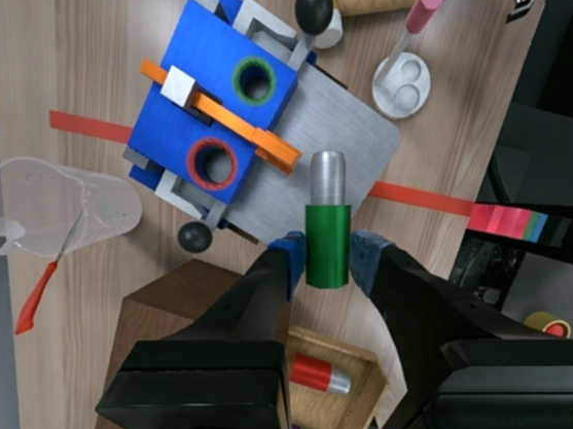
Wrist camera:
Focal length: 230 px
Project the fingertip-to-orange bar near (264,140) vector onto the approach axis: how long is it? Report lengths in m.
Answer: 0.032 m
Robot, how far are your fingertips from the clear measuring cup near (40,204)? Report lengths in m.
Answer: 0.322 m
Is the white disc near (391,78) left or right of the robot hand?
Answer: right
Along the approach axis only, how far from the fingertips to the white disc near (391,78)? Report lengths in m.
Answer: 0.219 m
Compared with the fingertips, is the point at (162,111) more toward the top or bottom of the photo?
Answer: top
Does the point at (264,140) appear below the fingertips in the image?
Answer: no
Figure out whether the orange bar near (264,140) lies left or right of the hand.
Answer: left
